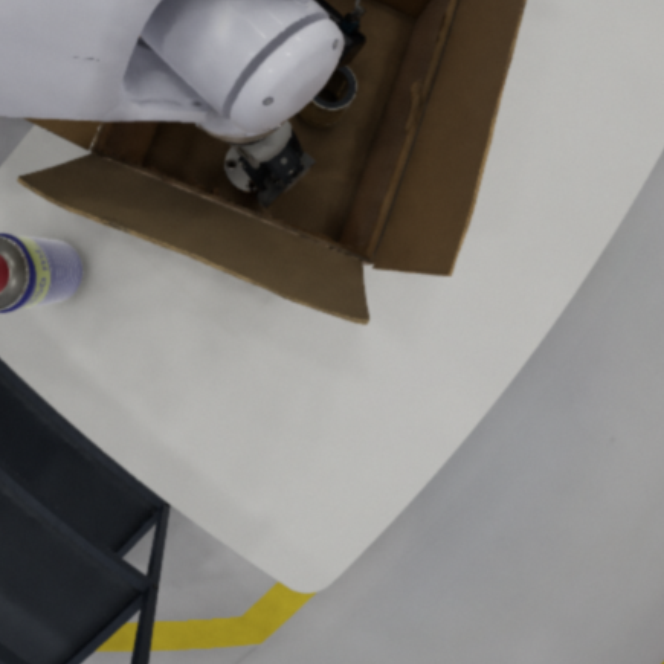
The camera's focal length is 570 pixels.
Check whether the spray can at 58,267 lies at a greater depth than the surface at 81,41. True or false? true
As seen in the photo, which lies farther from the camera: the surface at 51,492 or the surface at 542,222? Use a full sentence. Of the two, the surface at 51,492 and the surface at 542,222, the farther is the surface at 51,492.
which one is more distant the surface at 106,132 or the surface at 54,495
Use a full sentence. Between the surface at 54,495 and the surface at 106,132, the one that lies farther from the camera is the surface at 54,495.
I'm wondering how far the surface at 81,41 is from the spray can at 58,267. Use a full sentence. The actual distance between the spray can at 58,267 and the surface at 81,41 is close to 32.3 centimeters.
Who's farther from the camera here, the surface at 113,464 or the surface at 554,243? Use a full sentence. Of the surface at 113,464 and the surface at 554,243, the one farther from the camera is the surface at 113,464.
